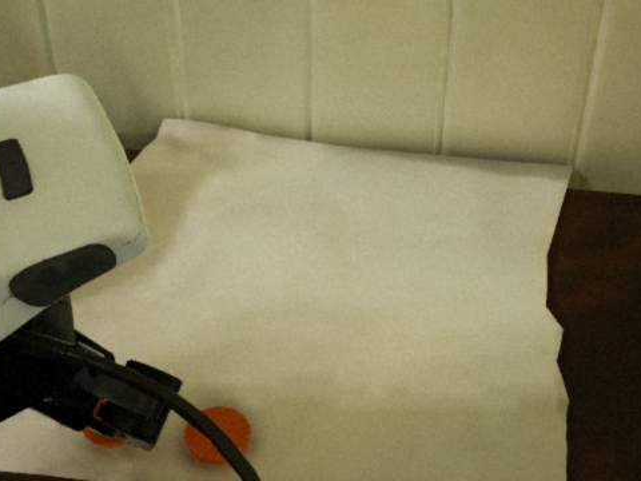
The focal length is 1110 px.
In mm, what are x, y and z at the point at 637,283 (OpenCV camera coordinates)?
(176, 24, 621)

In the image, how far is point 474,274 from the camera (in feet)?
2.044

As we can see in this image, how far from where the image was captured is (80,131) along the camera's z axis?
340 mm

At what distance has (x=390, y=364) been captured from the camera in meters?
0.573

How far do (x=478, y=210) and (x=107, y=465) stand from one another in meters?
0.274

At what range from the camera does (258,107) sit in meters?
0.711

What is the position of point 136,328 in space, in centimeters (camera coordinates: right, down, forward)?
(-9.9, 4.7, 59.2)

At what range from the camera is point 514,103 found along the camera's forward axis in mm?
681

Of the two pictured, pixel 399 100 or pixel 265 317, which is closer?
pixel 265 317

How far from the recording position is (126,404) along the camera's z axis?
1.371ft

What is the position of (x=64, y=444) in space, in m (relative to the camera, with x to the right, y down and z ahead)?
(-0.124, 0.099, 0.533)

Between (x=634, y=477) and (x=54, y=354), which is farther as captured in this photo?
(x=634, y=477)

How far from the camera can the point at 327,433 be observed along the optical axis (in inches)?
21.18

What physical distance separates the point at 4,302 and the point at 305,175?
380 mm

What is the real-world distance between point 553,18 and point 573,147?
0.092 metres

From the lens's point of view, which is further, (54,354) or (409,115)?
(409,115)

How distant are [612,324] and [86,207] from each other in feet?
1.169

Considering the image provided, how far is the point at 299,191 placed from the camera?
68.1 centimetres

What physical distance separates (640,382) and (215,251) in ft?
0.794

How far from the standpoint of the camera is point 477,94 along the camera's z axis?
0.680 m

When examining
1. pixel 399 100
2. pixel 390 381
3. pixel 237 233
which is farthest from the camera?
pixel 399 100

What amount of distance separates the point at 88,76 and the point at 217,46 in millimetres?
92

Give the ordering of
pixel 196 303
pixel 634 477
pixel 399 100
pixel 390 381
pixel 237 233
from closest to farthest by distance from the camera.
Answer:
pixel 634 477 → pixel 390 381 → pixel 196 303 → pixel 237 233 → pixel 399 100
